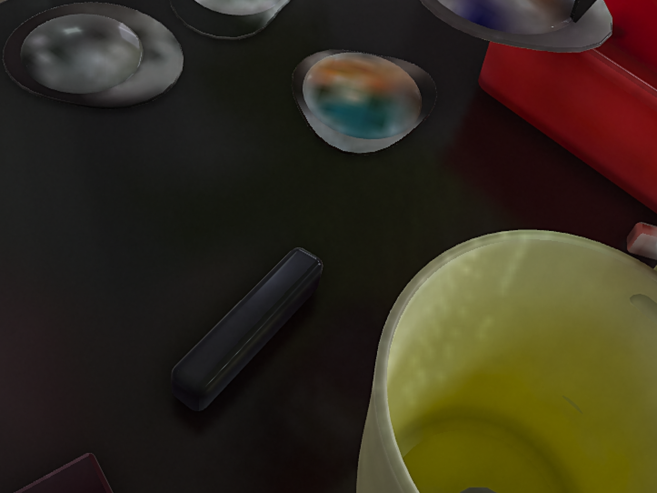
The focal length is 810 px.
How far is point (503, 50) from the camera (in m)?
0.361
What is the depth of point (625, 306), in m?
0.223
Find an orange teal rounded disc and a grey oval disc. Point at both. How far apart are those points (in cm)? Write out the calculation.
Orange teal rounded disc: pixel (373, 119), depth ≈ 35.5 cm
Grey oval disc: pixel (112, 60), depth ≈ 34.8 cm
Gap across the image ≈ 11.6 cm
Depth gap = 35.5 − 34.8 = 0.7 cm
Distance = √(gap across the image² + depth gap²) = √(11.6² + 0.7²) = 11.6 cm
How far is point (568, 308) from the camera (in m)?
0.232
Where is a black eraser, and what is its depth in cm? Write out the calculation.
Position in the image: (258, 308)
Edges: (179, 399), (314, 254)
Size in the image = √((314 − 179)² + (399 − 254)²) = 198 px
Physical size ≈ 6.6 cm
Distance = focal length × physical size ÷ size in the image = 810 × 6.6 ÷ 198 = 27.0 cm
